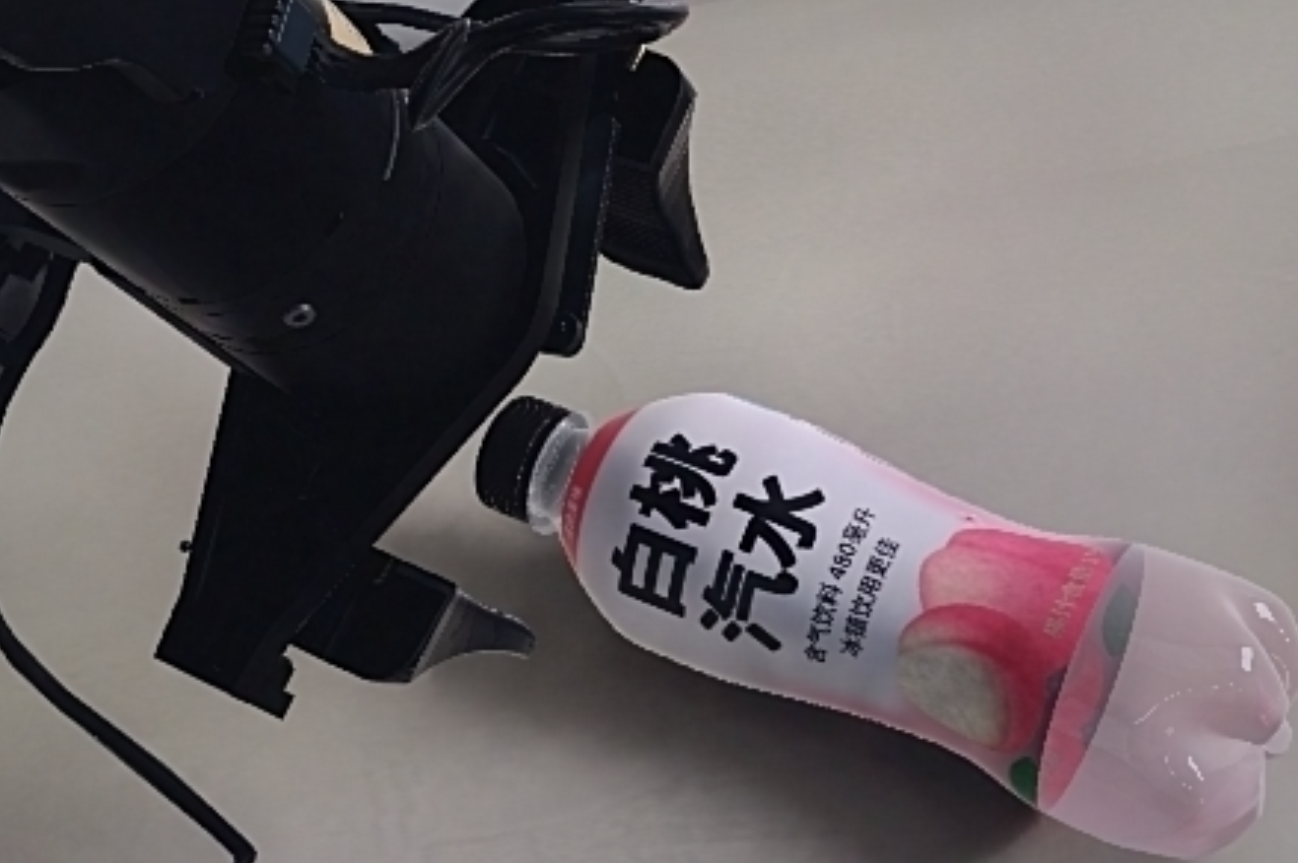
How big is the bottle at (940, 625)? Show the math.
Actual span ≈ 19.4 cm
Edge pixels: (519, 475), (1288, 750)
Span in pixels = √((1288 - 519)² + (750 - 475)²) = 817 px
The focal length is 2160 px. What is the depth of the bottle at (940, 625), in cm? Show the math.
Depth = focal length · actual span / span in pixels = 2160 · 19.4 / 817 = 51.3 cm
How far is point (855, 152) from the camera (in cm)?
71.4
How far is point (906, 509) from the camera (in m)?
0.504
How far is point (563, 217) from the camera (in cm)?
40.6
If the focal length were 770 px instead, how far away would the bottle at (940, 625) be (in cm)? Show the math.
Depth = focal length · actual span / span in pixels = 770 · 19.4 / 817 = 18.3 cm
